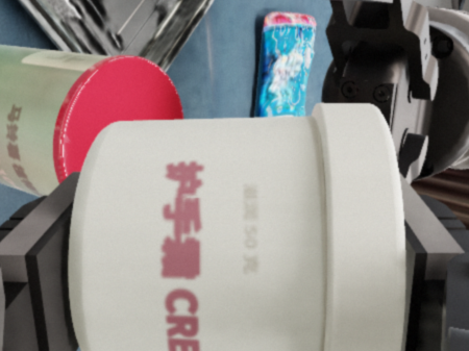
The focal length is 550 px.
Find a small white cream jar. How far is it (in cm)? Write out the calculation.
Location: (167, 212)
Edge pixels: (68, 252), (326, 252)
Size in the image = 326 − 68 = 258 px
True size ≈ 3.7 cm
Distance from the camera = focal length × true size / size in the image = 550 × 3.7 / 258 = 7.9 cm
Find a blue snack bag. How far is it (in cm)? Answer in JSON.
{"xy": [294, 56], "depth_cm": 64.8}
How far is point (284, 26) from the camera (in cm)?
63.4
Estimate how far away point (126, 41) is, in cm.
47.3
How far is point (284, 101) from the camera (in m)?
0.656
